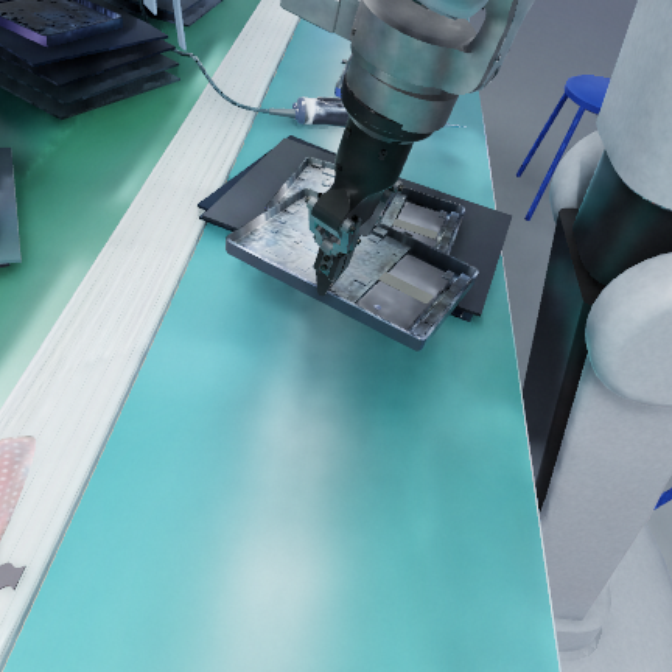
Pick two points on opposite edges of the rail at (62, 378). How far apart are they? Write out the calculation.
True size ≈ 9.0 cm
Opposite edges: (29, 363), (122, 406)
Apparent size = sqrt((122 - 29)^2 + (406 - 363)^2) = 102 px
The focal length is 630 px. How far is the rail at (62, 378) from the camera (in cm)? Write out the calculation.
Distance from the camera = focal length * true size / apparent size = 630 * 9.0 / 102 = 55.6 cm
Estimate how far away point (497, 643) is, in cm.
44.1
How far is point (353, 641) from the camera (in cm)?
42.4
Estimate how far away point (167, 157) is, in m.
0.79
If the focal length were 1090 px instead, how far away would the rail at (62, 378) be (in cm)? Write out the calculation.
Distance from the camera = focal length * true size / apparent size = 1090 * 9.0 / 102 = 96.2 cm
